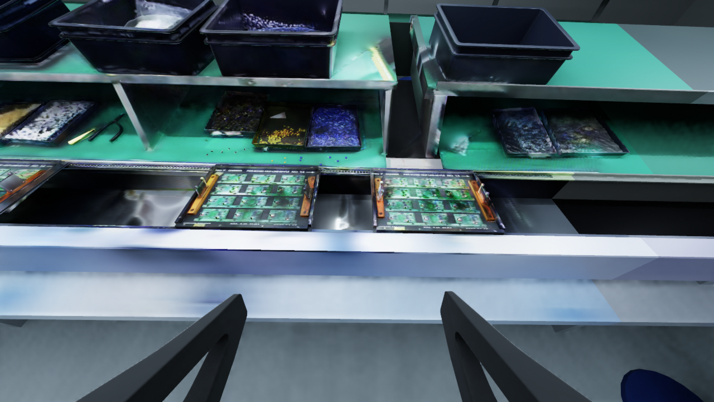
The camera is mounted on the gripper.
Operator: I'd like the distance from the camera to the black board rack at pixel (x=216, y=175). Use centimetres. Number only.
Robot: 64.6
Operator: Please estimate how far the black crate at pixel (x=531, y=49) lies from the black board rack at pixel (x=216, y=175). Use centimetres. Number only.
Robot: 89.3
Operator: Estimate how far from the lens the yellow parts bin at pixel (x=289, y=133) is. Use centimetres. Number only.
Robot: 75.6
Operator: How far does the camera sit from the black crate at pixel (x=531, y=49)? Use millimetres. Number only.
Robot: 551
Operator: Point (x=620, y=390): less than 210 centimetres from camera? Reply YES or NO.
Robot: YES
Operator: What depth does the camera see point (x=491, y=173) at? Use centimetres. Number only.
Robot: 71.0
